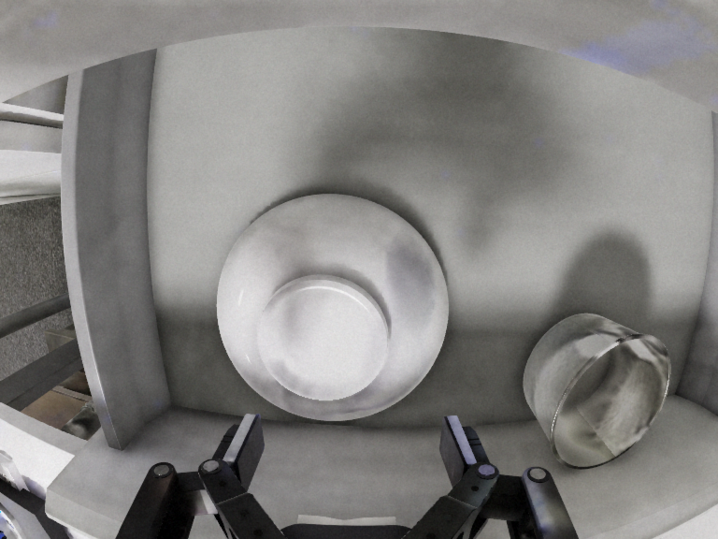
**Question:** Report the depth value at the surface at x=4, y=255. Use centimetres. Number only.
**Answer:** 95.3

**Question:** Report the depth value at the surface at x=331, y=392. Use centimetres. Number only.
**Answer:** 19.6

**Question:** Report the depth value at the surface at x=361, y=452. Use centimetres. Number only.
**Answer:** 22.7

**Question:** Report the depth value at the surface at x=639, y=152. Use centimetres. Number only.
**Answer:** 20.8

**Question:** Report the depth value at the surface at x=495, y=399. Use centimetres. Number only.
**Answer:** 24.9

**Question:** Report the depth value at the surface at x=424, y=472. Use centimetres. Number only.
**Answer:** 20.5

